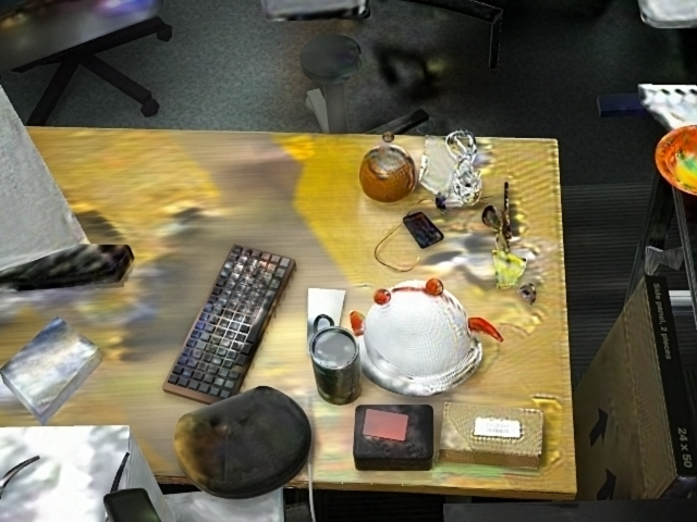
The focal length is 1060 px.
Query: So how far away from us is the wrapper at (509, 270) in this picture? Use m.
Result: 1.90m
Query: So how far away from us is the black box at (388, 435) in this picture? Use m.
Result: 1.67m
Query: So how far away from us is the keyboard at (245, 275) in this picture? Use m.
Result: 1.92m
Query: So how far away from us is the dark cup at (344, 362) in this picture? Use m.
Result: 1.68m
Query: So how far away from us is the black case at (236, 446) in this picture? Use m.
Result: 1.66m
Query: So how far away from us is the spot at (506, 185) in this picture? Use m.
Result: 2.02m
